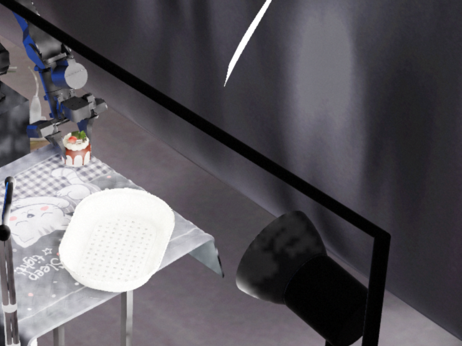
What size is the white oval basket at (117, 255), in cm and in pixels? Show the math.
Physical size: about 22.5 cm
Edges: (69, 221), (163, 256)
Apparent size = sqrt((163 - 69)^2 + (256 - 221)^2) = 100 px
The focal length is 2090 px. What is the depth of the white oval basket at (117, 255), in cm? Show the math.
Depth = focal length * physical size / apparent size = 2090 * 22.5 / 100 = 470.2 cm
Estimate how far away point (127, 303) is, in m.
4.68
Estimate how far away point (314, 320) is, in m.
3.87
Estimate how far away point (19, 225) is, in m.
4.56
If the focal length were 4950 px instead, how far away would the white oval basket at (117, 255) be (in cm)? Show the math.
Depth = focal length * physical size / apparent size = 4950 * 22.5 / 100 = 1113.8 cm
